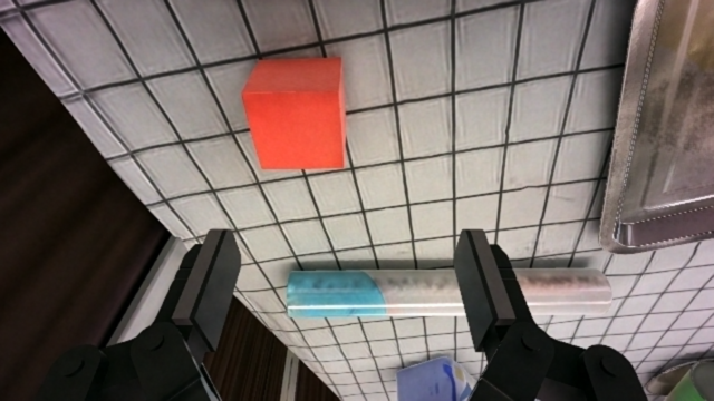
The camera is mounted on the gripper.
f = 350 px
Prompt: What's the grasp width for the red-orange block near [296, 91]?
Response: 5.8 cm

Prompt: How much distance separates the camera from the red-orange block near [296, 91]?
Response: 17.6 cm

